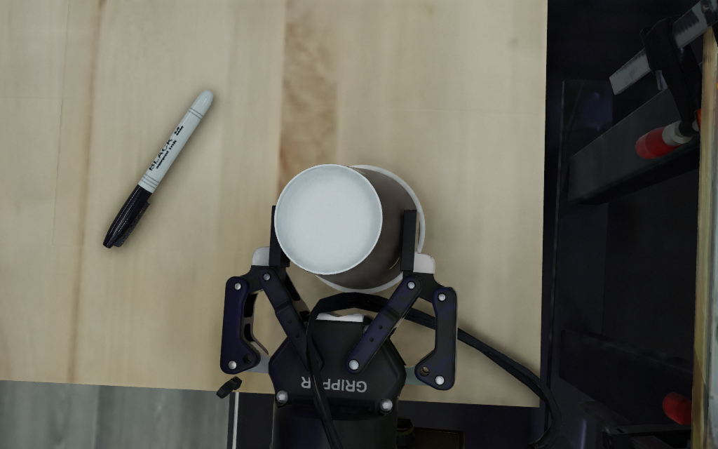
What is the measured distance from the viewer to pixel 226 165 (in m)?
0.541

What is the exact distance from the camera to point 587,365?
1.008 m

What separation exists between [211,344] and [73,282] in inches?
4.45

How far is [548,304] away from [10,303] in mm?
1045

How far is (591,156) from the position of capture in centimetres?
106.2

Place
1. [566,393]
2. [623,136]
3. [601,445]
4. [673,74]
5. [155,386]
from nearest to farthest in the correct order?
[155,386] → [673,74] → [623,136] → [566,393] → [601,445]

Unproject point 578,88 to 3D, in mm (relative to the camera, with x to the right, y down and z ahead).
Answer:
(366, -228, 1221)

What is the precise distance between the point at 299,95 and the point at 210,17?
3.58 inches

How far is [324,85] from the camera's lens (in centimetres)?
54.1

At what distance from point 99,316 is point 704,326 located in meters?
0.437

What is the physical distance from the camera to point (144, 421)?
140.4cm

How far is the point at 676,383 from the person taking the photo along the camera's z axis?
2.226 feet

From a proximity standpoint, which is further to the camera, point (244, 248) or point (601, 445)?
point (601, 445)

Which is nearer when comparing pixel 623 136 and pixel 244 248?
pixel 244 248

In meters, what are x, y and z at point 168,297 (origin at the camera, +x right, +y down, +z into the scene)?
(-0.140, 0.053, 0.536)

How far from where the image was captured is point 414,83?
538 mm

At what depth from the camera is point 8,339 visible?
540 mm
